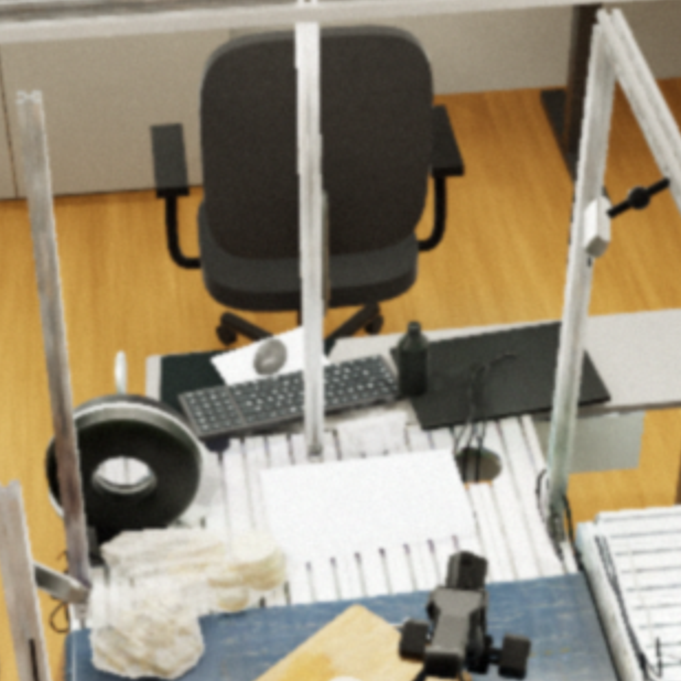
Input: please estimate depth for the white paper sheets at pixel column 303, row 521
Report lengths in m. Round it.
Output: Measured from the camera, the white paper sheets at pixel column 303, row 521 is 3.1 m away.
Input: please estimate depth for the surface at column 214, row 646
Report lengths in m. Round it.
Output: Measured from the camera, the surface at column 214, row 646 is 2.9 m away.
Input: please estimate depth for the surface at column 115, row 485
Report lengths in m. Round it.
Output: Measured from the camera, the surface at column 115, row 485 is 3.0 m away.
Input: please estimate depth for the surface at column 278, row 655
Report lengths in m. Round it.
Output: Measured from the camera, the surface at column 278, row 655 is 2.9 m away.
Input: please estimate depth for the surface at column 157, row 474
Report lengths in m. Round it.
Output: Measured from the camera, the surface at column 157, row 474 is 3.0 m away.
